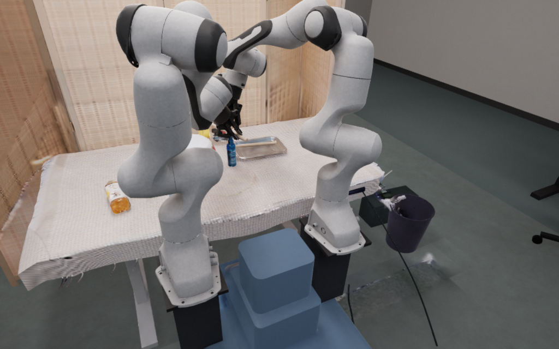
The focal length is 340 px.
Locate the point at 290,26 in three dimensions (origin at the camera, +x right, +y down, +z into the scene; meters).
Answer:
(0.034, -0.454, 1.042)

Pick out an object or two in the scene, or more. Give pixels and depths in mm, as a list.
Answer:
- blue spray bottle (230, 162): 1536 mm
- drink bottle (122, 201): 1230 mm

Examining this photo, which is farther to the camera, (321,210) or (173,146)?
(321,210)

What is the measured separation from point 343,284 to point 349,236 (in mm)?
331

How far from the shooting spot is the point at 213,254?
3.381 ft

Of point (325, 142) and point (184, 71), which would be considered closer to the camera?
point (184, 71)

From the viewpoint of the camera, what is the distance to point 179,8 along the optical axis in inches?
28.61

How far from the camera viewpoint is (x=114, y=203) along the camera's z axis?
47.83 inches

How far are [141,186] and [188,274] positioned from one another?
282 millimetres

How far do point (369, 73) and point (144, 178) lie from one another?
649 mm

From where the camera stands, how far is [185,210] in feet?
2.87

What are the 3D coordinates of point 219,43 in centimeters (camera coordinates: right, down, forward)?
(-11.6, -25.3, 65.4)

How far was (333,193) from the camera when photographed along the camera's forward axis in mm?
1085

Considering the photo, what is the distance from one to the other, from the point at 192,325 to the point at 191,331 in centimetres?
3.1

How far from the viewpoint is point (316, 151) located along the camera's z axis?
41.25 inches

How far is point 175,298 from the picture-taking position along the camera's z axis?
92.5cm

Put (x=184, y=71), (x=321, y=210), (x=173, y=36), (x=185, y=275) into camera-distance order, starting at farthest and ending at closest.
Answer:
1. (x=321, y=210)
2. (x=185, y=275)
3. (x=184, y=71)
4. (x=173, y=36)

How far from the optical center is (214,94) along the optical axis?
103.3 centimetres
